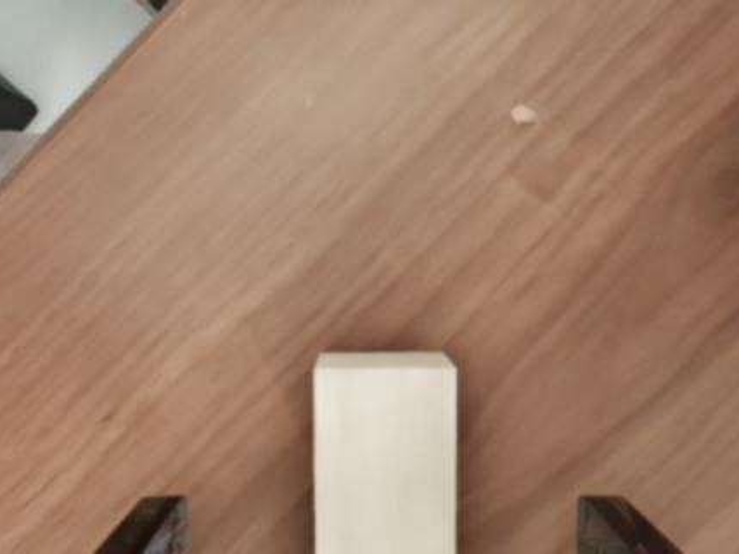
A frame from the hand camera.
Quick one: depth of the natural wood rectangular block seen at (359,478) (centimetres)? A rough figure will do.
9 centimetres
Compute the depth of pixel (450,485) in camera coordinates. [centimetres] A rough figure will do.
9 centimetres
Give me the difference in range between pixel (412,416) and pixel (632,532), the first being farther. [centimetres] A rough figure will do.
2 centimetres
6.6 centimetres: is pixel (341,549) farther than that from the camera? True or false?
true
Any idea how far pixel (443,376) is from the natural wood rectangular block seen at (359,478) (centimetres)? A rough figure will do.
3 centimetres
